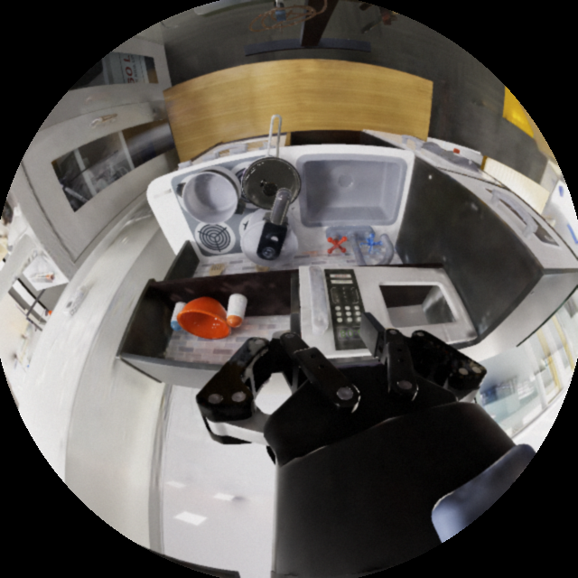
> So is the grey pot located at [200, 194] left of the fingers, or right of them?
left
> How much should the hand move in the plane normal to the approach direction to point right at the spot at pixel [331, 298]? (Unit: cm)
right: 2.4 cm, then down: 1.2 cm
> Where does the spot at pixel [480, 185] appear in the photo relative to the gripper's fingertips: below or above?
above
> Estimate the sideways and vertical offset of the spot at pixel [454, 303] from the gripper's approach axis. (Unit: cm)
right: 23.7 cm, then down: 1.9 cm
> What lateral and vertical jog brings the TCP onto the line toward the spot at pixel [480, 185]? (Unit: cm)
right: 34.4 cm, then up: 20.6 cm
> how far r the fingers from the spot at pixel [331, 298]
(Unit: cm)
10.9 cm
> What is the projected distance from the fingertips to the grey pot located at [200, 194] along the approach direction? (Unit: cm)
30.6 cm
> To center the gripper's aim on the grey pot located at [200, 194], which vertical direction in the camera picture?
up
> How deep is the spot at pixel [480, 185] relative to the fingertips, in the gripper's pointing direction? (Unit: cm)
12.9 cm
